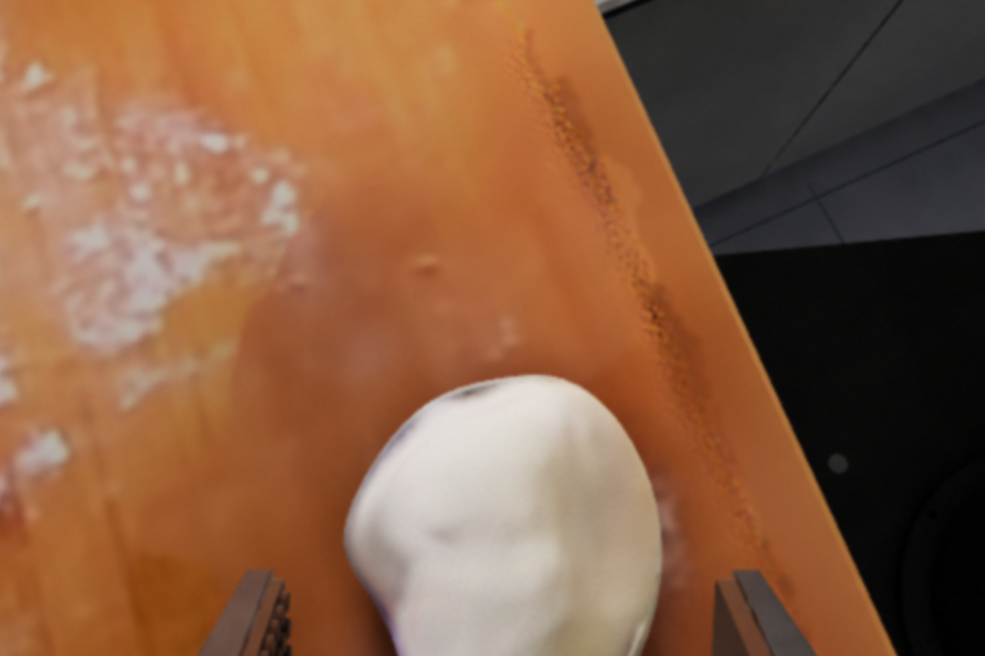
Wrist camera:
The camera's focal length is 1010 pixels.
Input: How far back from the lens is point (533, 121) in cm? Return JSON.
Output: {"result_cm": 24.2}
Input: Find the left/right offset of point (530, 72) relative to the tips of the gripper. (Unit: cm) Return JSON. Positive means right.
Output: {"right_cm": 0.9}
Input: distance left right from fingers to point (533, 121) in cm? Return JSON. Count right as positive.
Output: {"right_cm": 1.0}
